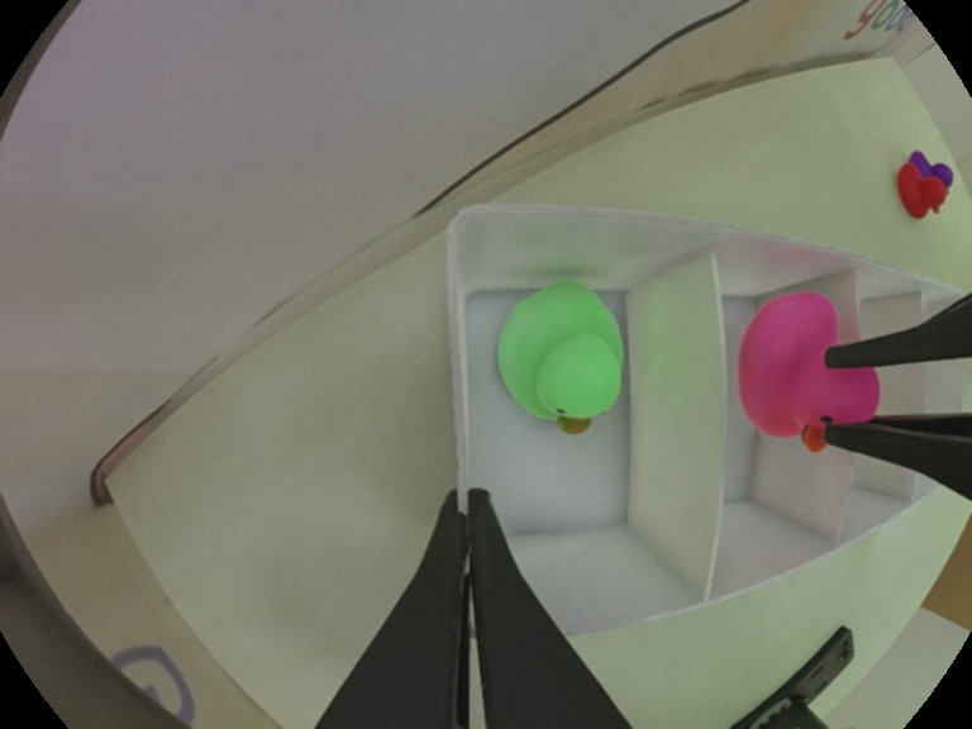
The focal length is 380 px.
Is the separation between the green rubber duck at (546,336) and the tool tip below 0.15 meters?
Yes
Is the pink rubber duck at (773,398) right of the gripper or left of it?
Right.
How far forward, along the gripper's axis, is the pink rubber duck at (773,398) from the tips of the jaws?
Something like 9 millimeters.
